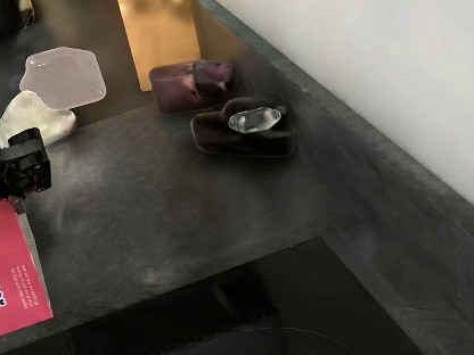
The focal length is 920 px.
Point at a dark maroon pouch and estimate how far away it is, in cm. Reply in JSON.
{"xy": [174, 90], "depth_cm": 110.6}
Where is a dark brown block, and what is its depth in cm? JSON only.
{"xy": [250, 128], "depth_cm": 92.0}
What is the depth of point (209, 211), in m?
0.930
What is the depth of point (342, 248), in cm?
82.3
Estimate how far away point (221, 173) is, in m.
0.987
